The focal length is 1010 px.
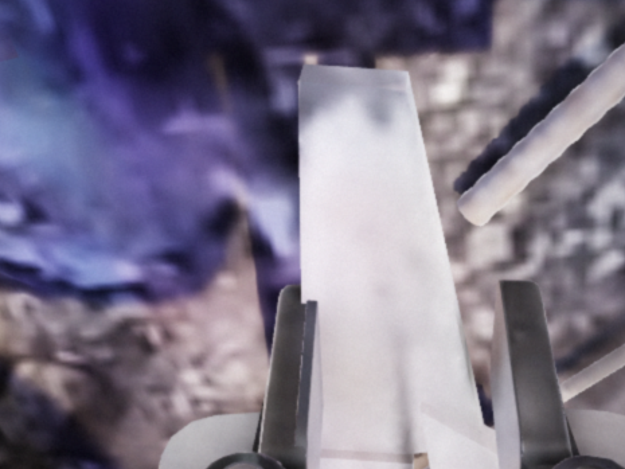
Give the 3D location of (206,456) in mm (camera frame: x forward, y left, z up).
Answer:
(129, 14, -28)

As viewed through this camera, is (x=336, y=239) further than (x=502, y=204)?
No

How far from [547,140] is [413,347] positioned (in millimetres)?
86

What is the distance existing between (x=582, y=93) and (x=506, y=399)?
96mm

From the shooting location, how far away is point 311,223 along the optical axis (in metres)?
0.140

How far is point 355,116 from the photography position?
12.9 centimetres

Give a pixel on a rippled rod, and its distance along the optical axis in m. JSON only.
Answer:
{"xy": [597, 92], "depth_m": 0.211}

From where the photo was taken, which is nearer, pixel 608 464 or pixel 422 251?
pixel 608 464

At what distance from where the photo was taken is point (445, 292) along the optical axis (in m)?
0.144

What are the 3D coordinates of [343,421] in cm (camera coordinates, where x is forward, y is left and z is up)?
(16.2, -0.5, -3.0)

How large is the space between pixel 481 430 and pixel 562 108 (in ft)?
0.282

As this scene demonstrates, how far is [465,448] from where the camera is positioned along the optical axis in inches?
6.26

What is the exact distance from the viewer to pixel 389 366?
154mm

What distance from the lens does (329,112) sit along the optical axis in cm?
12.9

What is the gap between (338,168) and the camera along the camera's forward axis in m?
0.134

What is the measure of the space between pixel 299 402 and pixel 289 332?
1.5 centimetres

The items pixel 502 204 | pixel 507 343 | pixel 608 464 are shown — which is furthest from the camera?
pixel 502 204

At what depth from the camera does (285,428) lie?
0.128 m
